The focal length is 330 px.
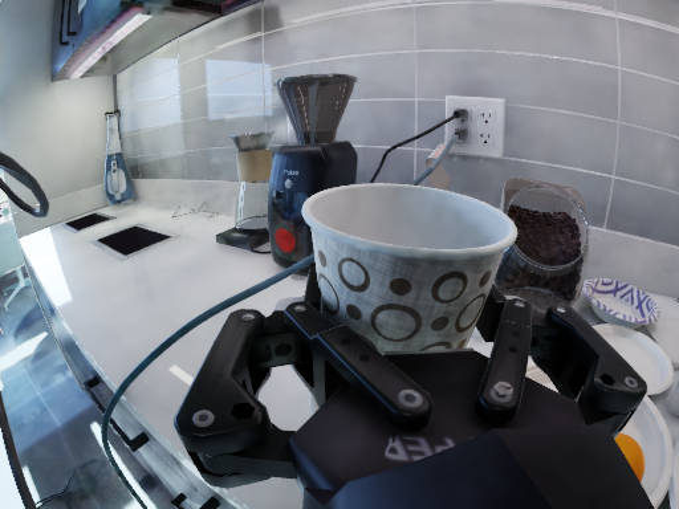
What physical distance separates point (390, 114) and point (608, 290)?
54.4cm

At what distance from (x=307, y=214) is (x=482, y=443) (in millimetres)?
97

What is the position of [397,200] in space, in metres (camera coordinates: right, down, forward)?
(0.031, -0.029, 0.173)

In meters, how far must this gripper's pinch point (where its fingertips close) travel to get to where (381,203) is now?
0.040

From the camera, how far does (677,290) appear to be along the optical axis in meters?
0.402

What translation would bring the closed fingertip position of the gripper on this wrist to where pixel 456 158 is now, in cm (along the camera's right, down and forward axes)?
(20.1, -20.0, 42.3)

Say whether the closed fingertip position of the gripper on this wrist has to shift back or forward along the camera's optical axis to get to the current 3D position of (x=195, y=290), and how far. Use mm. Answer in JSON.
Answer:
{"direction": "forward", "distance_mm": 355}

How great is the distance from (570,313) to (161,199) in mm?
1349

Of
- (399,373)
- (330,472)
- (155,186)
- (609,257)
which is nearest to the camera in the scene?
(330,472)

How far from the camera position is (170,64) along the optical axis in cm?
91.7

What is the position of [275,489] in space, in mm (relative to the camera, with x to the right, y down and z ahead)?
(-52, 189, 213)

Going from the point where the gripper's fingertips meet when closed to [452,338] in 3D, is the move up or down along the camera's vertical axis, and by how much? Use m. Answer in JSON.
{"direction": "down", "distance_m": 0.021}

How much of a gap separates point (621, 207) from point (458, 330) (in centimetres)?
59.6

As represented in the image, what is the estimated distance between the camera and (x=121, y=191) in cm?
122.0

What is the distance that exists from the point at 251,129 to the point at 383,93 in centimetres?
39.4

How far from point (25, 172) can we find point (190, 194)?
107.1 cm

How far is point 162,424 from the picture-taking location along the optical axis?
0.870ft

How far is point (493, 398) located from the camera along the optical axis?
0.229 feet

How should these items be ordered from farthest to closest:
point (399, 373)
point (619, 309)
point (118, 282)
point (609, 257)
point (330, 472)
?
point (118, 282), point (609, 257), point (619, 309), point (399, 373), point (330, 472)

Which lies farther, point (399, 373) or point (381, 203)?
point (381, 203)

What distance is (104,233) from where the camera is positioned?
0.868 meters

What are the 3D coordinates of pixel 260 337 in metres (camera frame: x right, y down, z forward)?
(-0.028, 0.029, 0.111)

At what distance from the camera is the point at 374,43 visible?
586 millimetres

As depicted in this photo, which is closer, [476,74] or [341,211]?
[341,211]

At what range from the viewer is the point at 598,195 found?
1.539ft

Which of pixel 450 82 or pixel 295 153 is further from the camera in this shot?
pixel 450 82

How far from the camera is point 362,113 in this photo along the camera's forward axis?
2.168 ft
